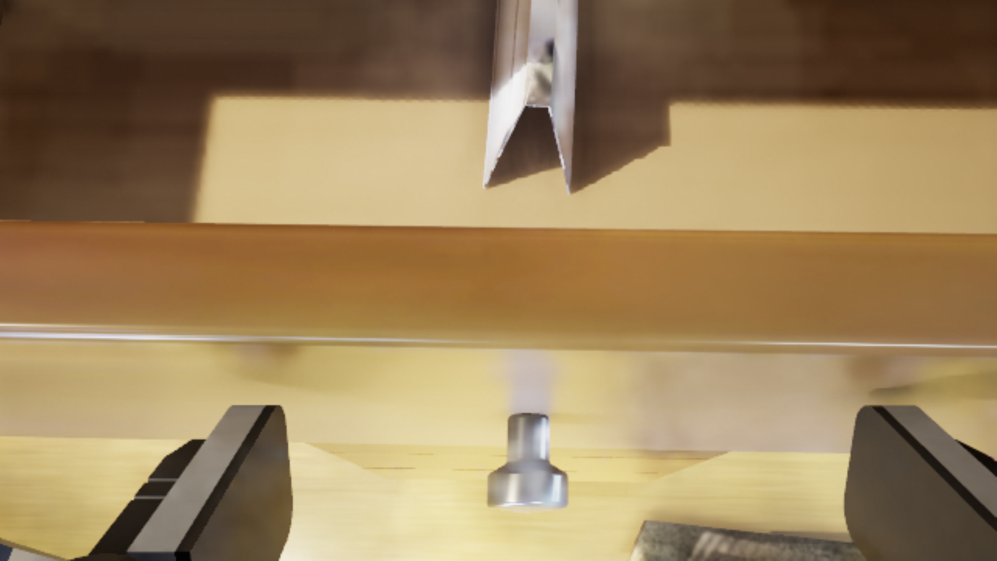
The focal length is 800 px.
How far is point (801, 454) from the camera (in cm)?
115.5
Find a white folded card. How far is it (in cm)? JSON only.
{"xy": [531, 27], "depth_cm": 18.8}
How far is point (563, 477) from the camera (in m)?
0.142
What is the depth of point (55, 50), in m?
0.232
